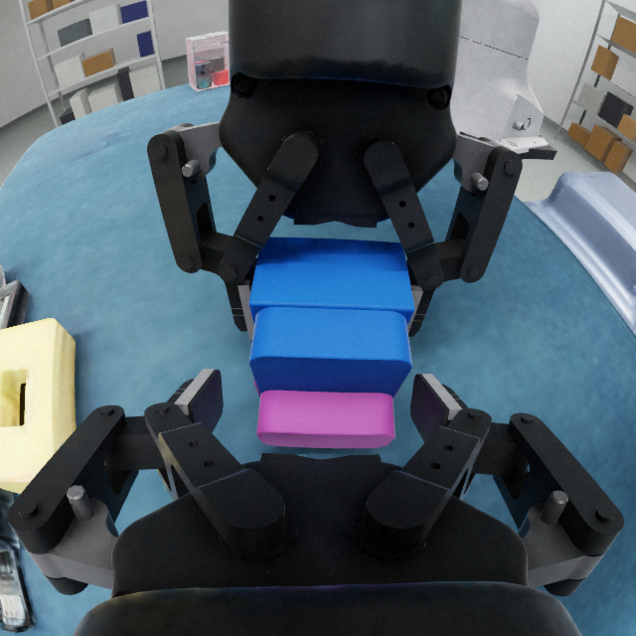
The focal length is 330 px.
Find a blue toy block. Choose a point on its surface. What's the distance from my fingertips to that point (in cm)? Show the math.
Where the fingertips would meet: at (317, 387), depth ~ 14.7 cm
Blue toy block: at (349, 292), depth ~ 12.3 cm
Ahead = object depth - fingertip depth = 12.3 - 14.7 = -2.4 cm
Right of the fingertips ~ 1.2 cm
Down from the fingertips ~ -4.1 cm
Straight-line distance = sqrt(ahead**2 + right**2 + down**2) = sqrt((-2.4)**2 + 1.2**2 + (-4.1)**2) = 4.9 cm
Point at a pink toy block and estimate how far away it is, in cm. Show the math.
Location: (292, 417)
Opposite edges: (258, 412), (394, 425)
Apparent span = sqrt((394 - 258)**2 + (425 - 412)**2) = 137 px
Real span ~ 5.7 cm
Distance = focal length * real span / apparent span = 330 * 5.7 / 137 = 13.7 cm
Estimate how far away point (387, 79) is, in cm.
6.7
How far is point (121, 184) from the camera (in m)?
0.316
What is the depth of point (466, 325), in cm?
21.8
